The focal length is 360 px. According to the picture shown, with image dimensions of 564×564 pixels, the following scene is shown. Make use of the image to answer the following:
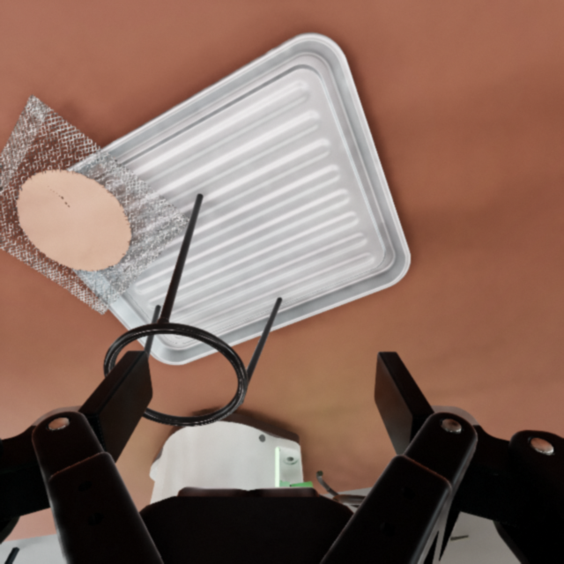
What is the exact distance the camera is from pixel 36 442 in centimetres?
8.5

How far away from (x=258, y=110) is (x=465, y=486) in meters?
0.234

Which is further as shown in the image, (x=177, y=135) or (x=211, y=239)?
(x=211, y=239)

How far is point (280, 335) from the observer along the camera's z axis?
35.2cm

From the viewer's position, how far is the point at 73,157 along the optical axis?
0.261 metres

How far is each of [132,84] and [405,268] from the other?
9.52 inches

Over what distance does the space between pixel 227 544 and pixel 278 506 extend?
0.012 m

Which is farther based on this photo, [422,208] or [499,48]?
[422,208]

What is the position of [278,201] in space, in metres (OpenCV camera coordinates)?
(-0.003, -0.062, 0.275)

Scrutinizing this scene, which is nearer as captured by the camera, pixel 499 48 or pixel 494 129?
pixel 499 48

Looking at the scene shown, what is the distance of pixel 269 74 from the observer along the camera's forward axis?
0.232m

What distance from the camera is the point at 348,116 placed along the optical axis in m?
0.244

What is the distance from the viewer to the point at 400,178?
270 mm

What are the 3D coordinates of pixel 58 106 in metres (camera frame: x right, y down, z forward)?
(-0.153, -0.120, 0.243)

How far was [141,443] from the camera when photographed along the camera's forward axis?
44.7 centimetres

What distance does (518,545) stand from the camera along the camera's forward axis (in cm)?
8.4

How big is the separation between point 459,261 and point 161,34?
28.0 cm
